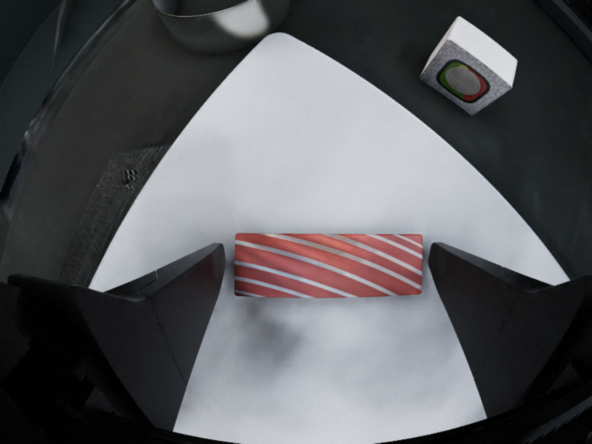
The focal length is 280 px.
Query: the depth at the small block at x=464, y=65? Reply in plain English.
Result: The distance from the camera to the small block at x=464, y=65 is 0.094m.
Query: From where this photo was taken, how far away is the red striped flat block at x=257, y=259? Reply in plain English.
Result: Seen from the camera, the red striped flat block at x=257, y=259 lies at a depth of 0.104m.
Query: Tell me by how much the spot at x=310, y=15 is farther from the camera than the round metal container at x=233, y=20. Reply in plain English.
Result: The range offset of the spot at x=310, y=15 beyond the round metal container at x=233, y=20 is 0.024m.
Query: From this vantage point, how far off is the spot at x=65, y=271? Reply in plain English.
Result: Seen from the camera, the spot at x=65, y=271 lies at a depth of 0.124m.
